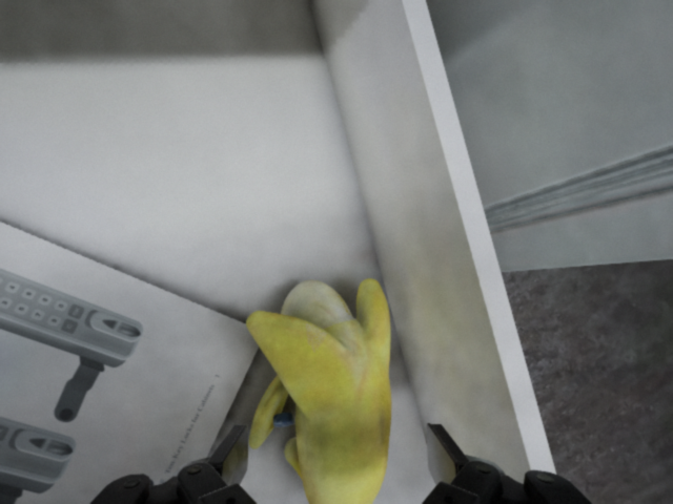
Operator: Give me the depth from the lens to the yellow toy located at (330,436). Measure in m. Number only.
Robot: 0.150
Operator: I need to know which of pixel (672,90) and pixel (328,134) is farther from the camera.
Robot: pixel (328,134)
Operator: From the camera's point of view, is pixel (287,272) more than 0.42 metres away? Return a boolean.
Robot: false
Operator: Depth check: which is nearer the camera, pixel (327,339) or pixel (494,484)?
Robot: pixel (494,484)
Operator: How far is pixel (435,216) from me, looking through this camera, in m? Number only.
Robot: 0.162
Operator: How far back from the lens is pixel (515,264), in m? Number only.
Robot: 0.266
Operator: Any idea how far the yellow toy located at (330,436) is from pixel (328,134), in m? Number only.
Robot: 0.188
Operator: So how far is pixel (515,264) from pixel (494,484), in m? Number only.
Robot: 0.199
